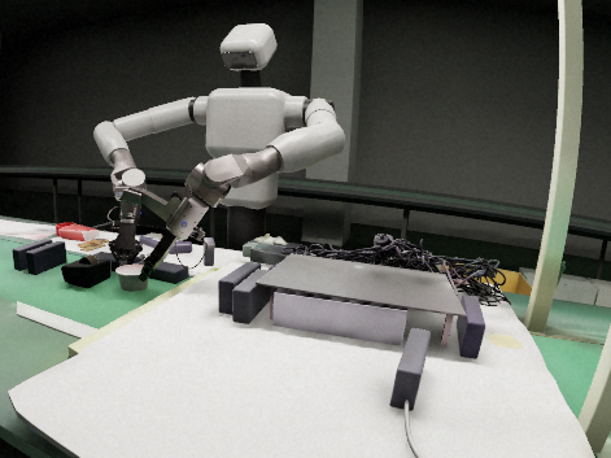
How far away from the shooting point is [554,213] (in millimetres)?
808

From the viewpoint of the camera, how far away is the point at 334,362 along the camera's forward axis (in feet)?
2.002

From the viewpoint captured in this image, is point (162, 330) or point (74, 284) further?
point (74, 284)

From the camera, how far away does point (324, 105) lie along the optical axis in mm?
1202

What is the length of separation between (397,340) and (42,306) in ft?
2.403

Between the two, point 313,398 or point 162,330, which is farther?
point 162,330

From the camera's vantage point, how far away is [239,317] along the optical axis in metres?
0.719

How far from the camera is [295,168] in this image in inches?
38.24

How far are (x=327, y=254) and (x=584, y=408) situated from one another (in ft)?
2.067

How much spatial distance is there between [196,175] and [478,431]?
2.255 ft

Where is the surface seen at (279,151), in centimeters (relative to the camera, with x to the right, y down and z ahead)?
(-5.6, -17.2, 93.6)

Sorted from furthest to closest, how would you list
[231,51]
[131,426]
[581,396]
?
[231,51]
[581,396]
[131,426]

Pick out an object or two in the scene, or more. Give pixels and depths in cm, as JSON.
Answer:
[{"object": "grey flat platform", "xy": [308, 296], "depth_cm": 70.7}, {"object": "dark grey adapter", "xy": [414, 345], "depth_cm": 55.2}, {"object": "black tape dispenser", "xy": [84, 271], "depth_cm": 90.4}]

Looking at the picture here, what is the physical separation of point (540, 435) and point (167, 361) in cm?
51.7

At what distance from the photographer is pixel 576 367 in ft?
2.292

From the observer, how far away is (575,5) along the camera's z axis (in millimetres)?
711

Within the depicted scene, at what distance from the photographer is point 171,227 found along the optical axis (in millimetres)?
864

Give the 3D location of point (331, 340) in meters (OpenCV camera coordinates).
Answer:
(0.044, 0.183, 0.688)
